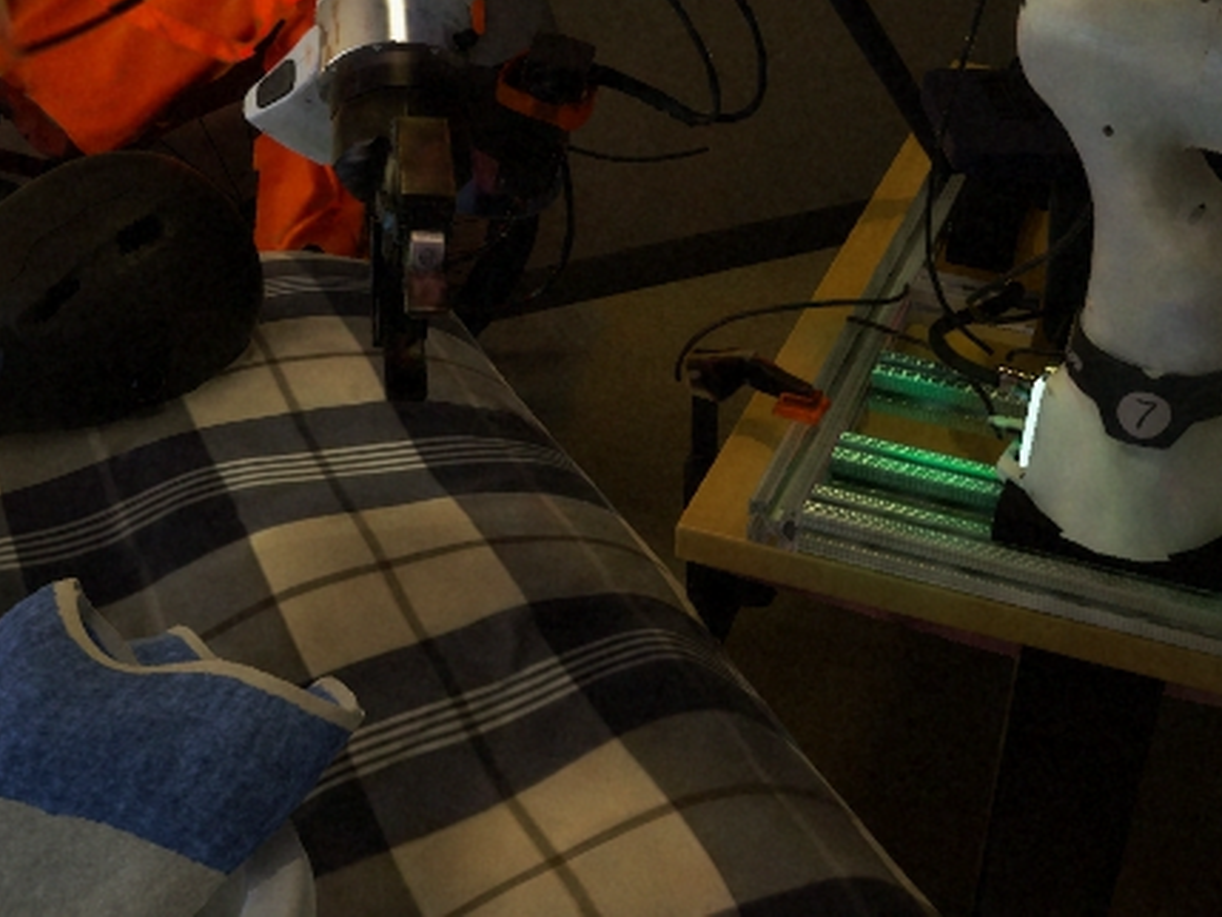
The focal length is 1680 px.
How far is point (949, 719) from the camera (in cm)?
208.0
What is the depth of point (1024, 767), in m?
1.255
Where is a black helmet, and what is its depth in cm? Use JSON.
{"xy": [72, 294], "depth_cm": 131.9}
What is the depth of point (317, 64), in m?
0.913
